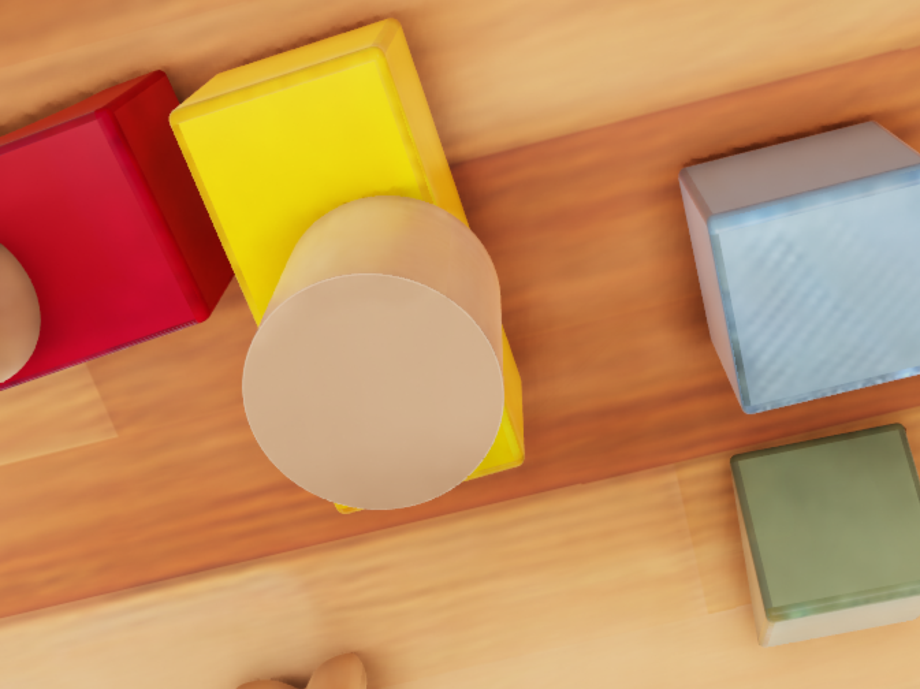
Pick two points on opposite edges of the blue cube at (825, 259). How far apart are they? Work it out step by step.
Actual size ≈ 3.8 cm
Opposite edges: (796, 139), (856, 389)
Size in pixels = √((856 - 796)² + (389 - 139)²) = 257 px
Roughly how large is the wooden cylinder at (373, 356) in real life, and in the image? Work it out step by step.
Actual size ≈ 3.9 cm
Opposite edges: (373, 196), (373, 509)
Size in pixels = 509 - 196 = 313 px
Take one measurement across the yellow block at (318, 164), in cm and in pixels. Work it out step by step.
Actual size ≈ 3.4 cm
Opposite edges: (207, 213), (431, 116)
Size in pixels = √((431 - 207)² + (213 - 116)²) = 244 px
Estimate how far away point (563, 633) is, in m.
0.22
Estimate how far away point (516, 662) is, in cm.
22.0
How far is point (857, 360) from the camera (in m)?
0.16
